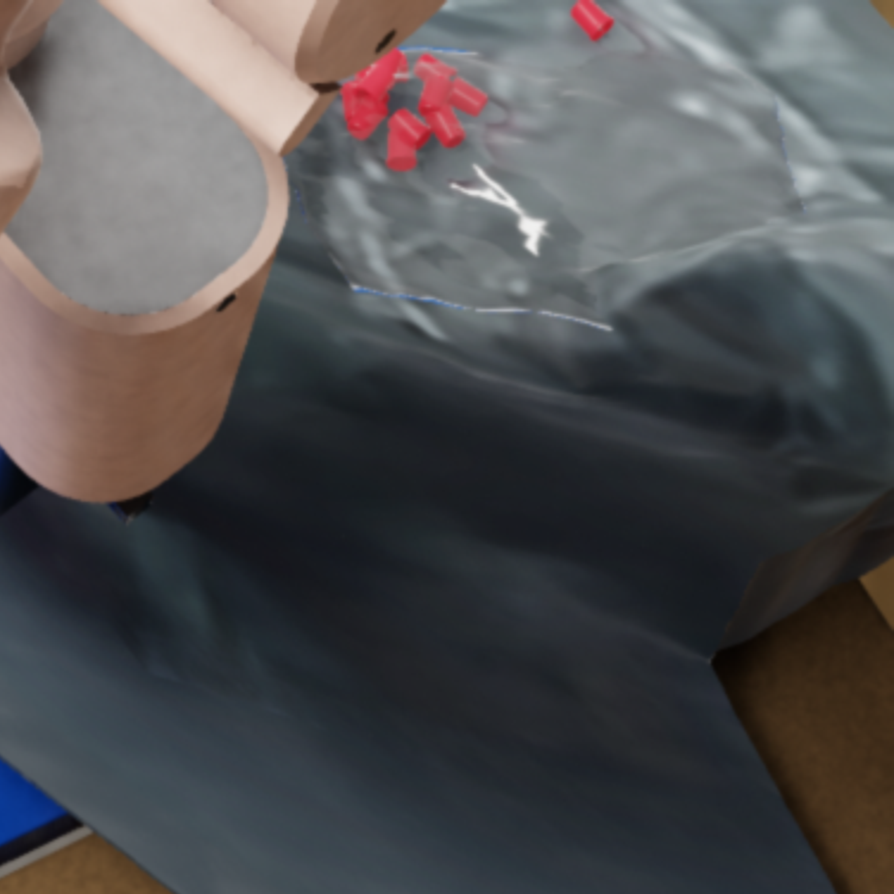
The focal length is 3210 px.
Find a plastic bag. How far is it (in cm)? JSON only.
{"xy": [462, 172], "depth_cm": 85.6}
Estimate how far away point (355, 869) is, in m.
0.793
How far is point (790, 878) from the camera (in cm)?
76.7
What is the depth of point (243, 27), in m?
0.427
